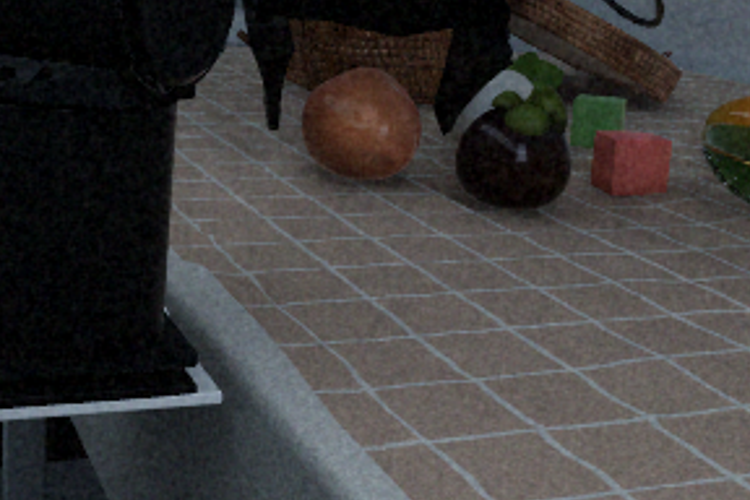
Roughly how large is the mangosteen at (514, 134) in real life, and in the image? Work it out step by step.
Actual span ~ 6.4 cm
Opposite edges: (514, 91), (514, 210)
Apparent span = 210 - 91 = 119 px
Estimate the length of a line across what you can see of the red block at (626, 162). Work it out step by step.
Actual span ~ 4.7 cm
Opposite edges: (591, 162), (668, 162)
Apparent span = 668 - 591 = 77 px
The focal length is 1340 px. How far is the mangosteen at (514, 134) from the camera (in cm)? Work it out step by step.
Depth = focal length * actual span / apparent span = 1340 * 6.4 / 119 = 72.1 cm
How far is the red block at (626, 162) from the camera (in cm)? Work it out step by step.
Depth = focal length * actual span / apparent span = 1340 * 4.7 / 77 = 81.8 cm
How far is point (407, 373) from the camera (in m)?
0.460
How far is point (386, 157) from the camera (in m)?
0.755
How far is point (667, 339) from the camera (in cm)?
51.6
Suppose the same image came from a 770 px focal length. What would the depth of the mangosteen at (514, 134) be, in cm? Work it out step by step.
Depth = focal length * actual span / apparent span = 770 * 6.4 / 119 = 41.4 cm
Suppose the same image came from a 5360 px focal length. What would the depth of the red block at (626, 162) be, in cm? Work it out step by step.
Depth = focal length * actual span / apparent span = 5360 * 4.7 / 77 = 327.2 cm
